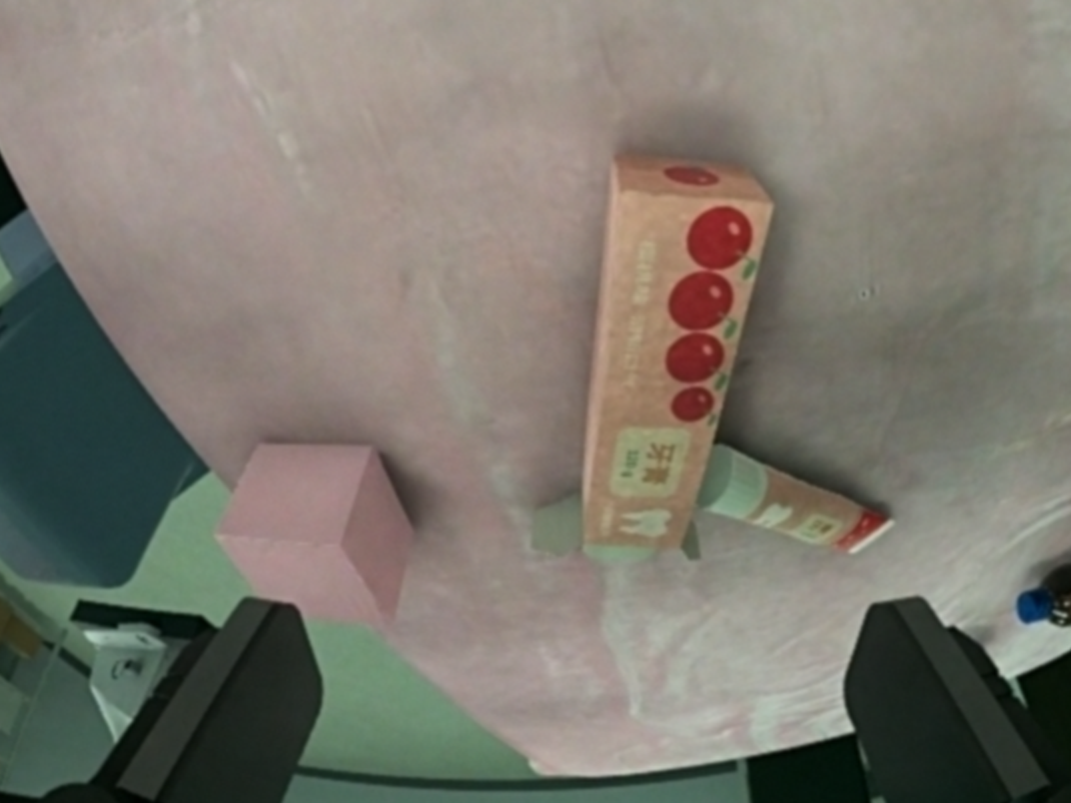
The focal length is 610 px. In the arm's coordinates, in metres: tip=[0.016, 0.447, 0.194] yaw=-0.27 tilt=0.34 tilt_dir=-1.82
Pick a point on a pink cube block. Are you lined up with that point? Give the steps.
Pink cube block: at (329, 515)
Spot straight below the gripper: (580, 194)
Error right in the picture ≈ -0.111 m
Error up in the picture ≈ -0.126 m
Picture right, in the arm's axes = (cos(yaw), sin(yaw)) = (cos(-0.27), sin(-0.27)) = (0.964, -0.267)
Picture up, in the arm's axes = (-sin(yaw), cos(yaw)) = (0.267, 0.964)
Move = error right × picture right + error up × picture up = -0.111 × (0.964, -0.267) + (-0.126) × (0.267, 0.964) = (-0.141, -0.092) m
Goal = tip + move = (0.016, 0.447) + (-0.141, -0.092) = (-0.125, 0.355) m
Length of the move = √((-0.141)² + (-0.092)²) = 0.168 m
Lined up (within 0.02 m)? 0.168 ≥ 0.02, so no
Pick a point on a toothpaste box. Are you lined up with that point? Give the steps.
Toothpaste box: at (677, 383)
Spot straight below the gripper: (580, 194)
Error right in the picture ≈ 0.034 m
Error up in the picture ≈ -0.056 m
Picture right, in the arm's axes = (cos(yaw), sin(yaw)) = (cos(-0.27), sin(-0.27)) = (0.964, -0.267)
Picture up, in the arm's axes = (-sin(yaw), cos(yaw)) = (0.267, 0.964)
Move = error right × picture right + error up × picture up = 0.034 × (0.964, -0.267) + (-0.056) × (0.267, 0.964) = (0.018, -0.063) m
Goal = tip + move = (0.016, 0.447) + (0.018, -0.063) = (0.034, 0.384) m
Length of the move = √(0.018² + (-0.063)²) = 0.066 m
Lined up (within 0.02 m)? 0.066 ≥ 0.02, so no
